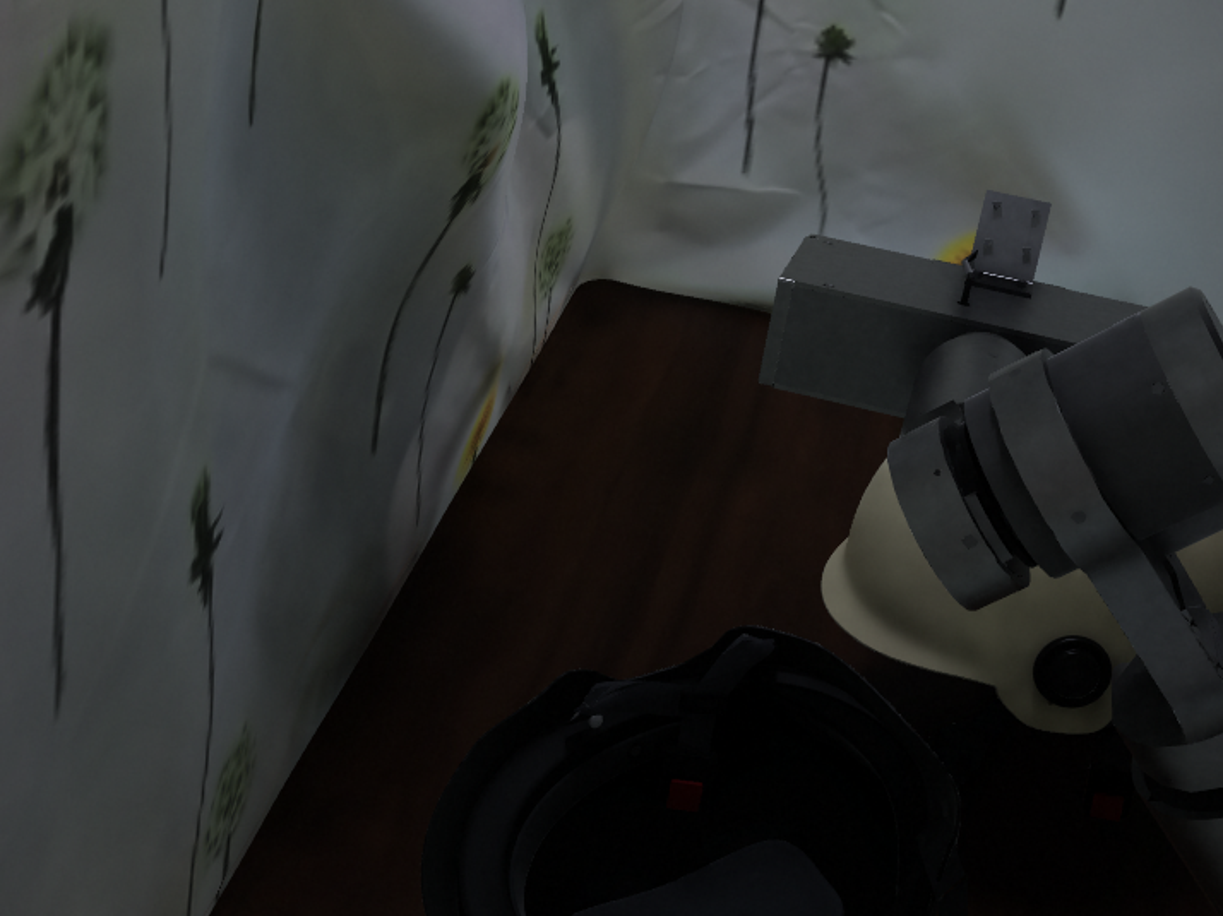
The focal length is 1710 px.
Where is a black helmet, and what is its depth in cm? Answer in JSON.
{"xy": [757, 870], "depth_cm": 90.5}
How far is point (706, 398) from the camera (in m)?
1.384
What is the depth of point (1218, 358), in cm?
45.9
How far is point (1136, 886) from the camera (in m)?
0.996
